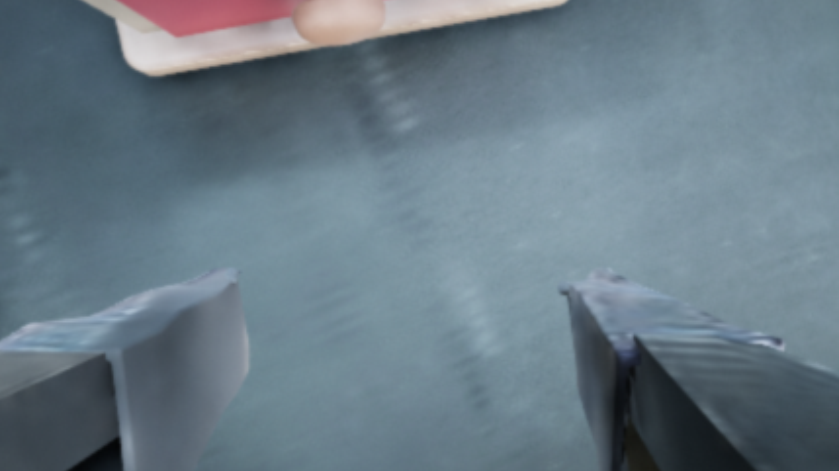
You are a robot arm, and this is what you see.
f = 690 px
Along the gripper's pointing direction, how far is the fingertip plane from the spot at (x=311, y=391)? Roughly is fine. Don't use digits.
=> eleven centimetres
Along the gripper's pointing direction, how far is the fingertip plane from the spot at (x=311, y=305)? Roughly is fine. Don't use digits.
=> twelve centimetres
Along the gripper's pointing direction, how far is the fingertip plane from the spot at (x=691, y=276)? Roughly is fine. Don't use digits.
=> thirteen centimetres
